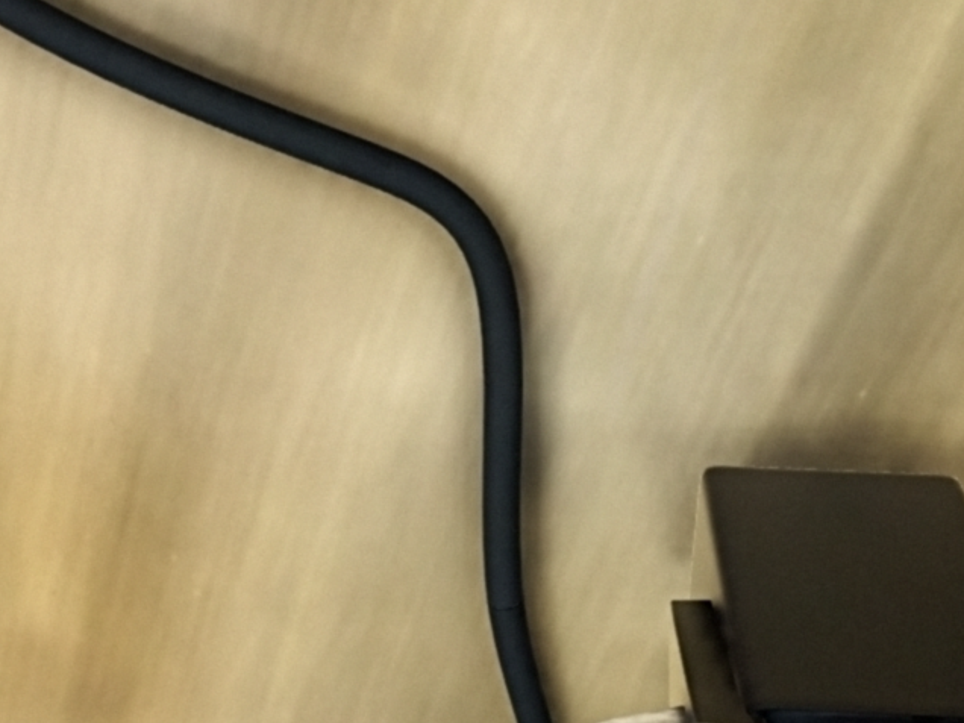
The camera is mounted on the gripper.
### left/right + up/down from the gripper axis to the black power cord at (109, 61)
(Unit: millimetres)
94 millimetres left, then 75 millimetres up

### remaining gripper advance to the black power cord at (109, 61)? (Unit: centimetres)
roughly 1.6 centimetres

